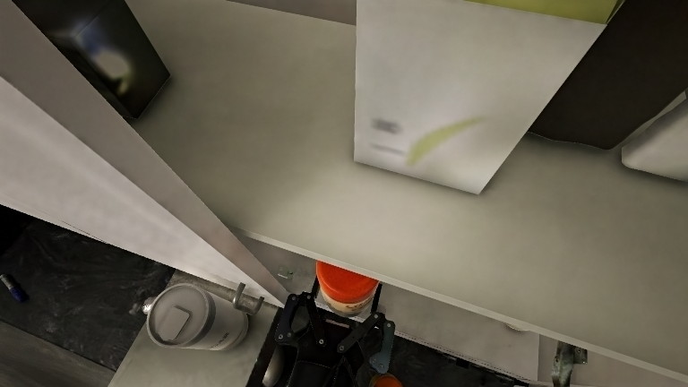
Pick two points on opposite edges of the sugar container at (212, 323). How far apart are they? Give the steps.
Physical size ≈ 8.7 cm
Edge pixels: (195, 349), (199, 287)
Apparent size = √((199 - 195)² + (349 - 287)²) = 62 px
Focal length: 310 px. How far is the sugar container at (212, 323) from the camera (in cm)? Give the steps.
Depth = focal length × physical size / apparent size = 310 × 8.7 / 62 = 43.5 cm
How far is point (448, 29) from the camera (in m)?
0.163
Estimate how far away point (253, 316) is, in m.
0.564
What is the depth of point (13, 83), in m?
0.098
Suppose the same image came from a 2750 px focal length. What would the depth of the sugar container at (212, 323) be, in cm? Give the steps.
Depth = focal length × physical size / apparent size = 2750 × 8.7 / 62 = 385.9 cm
